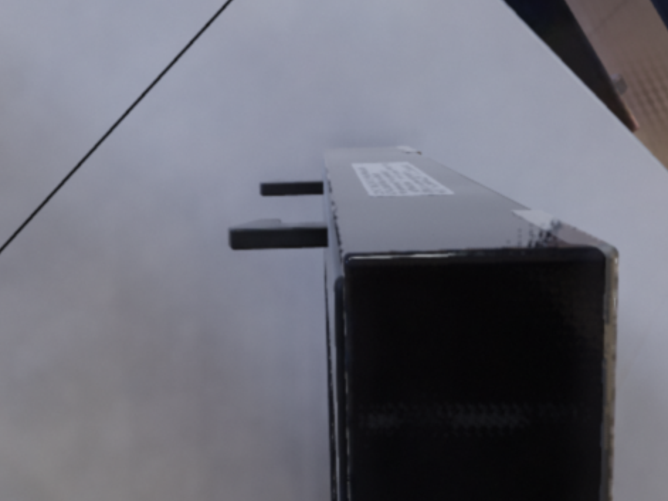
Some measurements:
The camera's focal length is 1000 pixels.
What is the direct line distance between the point at (550, 9) and the point at (450, 484) in cm? Round it. Write numbers in words.
Ninety-two centimetres.
Could you estimate how far the point at (447, 121) is from the camera in cm? Round it. Write numbers in words.
Forty-one centimetres.
Measure how much further back the point at (550, 9) is relative to the point at (380, 29). Use cm. Round it. Write numbers in words.
Fifty-eight centimetres.
Give the depth of the point at (115, 53) relative to the camera. Use cm. Round it. Write numbers in words.
Forty-one centimetres.
